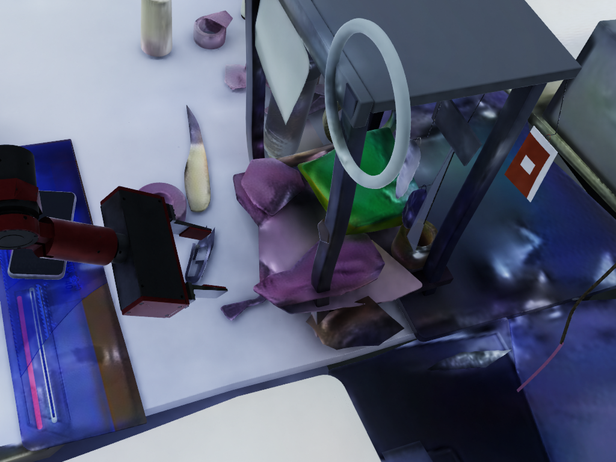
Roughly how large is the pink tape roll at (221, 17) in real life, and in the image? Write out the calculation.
Physical span ≈ 7.6 cm
Edge pixels: (204, 48), (216, 12)
Apparent span = √((216 - 204)² + (48 - 12)²) = 38 px
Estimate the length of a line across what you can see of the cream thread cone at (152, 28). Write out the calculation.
Physical span ≈ 5.5 cm
Edge pixels: (140, 28), (171, 28)
Apparent span = 171 - 140 = 31 px
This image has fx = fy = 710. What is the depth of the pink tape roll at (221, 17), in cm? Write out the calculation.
Depth = focal length × physical span / apparent span = 710 × 7.6 / 38 = 142.0 cm
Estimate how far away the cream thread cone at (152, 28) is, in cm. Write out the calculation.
Depth = focal length × physical span / apparent span = 710 × 5.5 / 31 = 126.0 cm
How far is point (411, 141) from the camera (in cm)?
74.3
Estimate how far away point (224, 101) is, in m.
1.278
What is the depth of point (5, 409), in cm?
89.5
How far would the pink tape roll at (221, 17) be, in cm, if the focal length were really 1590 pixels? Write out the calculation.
Depth = focal length × physical span / apparent span = 1590 × 7.6 / 38 = 318.0 cm
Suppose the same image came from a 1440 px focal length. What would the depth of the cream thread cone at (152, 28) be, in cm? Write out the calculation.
Depth = focal length × physical span / apparent span = 1440 × 5.5 / 31 = 255.5 cm
